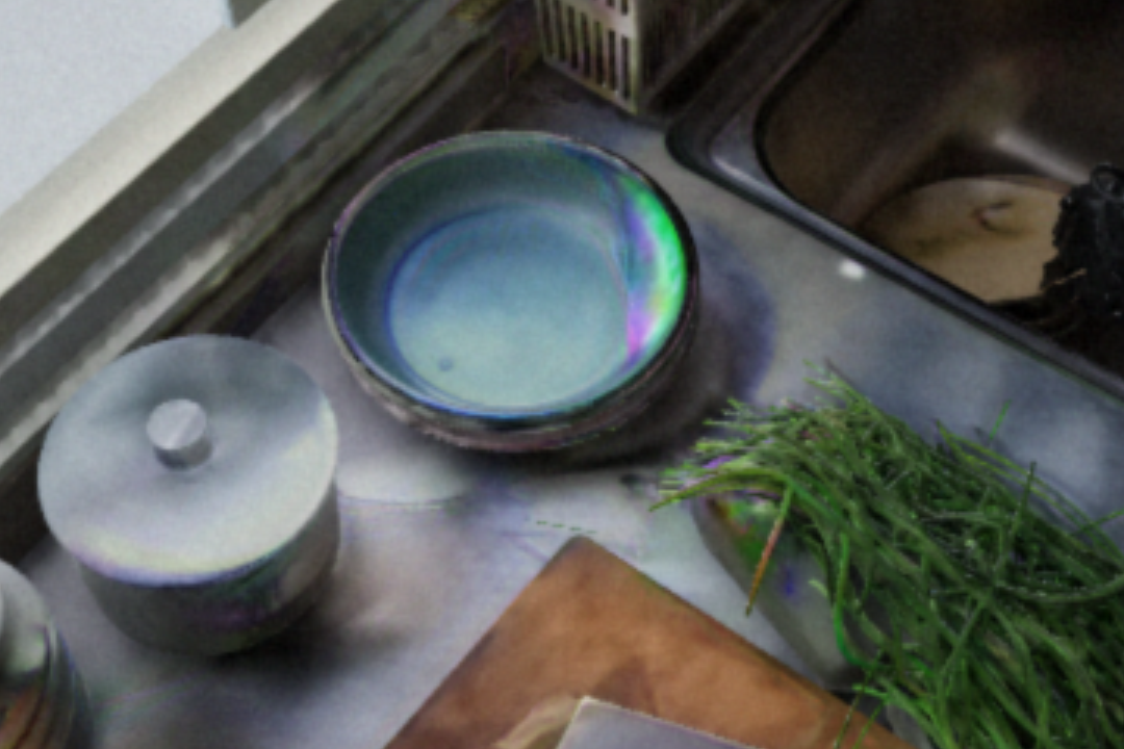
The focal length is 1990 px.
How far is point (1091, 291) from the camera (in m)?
1.249
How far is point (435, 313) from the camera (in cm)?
109.6
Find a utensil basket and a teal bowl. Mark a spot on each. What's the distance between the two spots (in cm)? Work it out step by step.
Utensil basket: at (707, 4), depth ≈ 120.8 cm
Teal bowl: at (535, 279), depth ≈ 111.5 cm
Gap across the image ≈ 19.8 cm
Depth gap = 120.8 - 111.5 = 9.3 cm
Distance = sqrt(gap across the image^2 + depth gap^2) = sqrt(19.8^2 + 9.3^2) = 21.9 cm
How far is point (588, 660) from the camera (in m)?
0.983
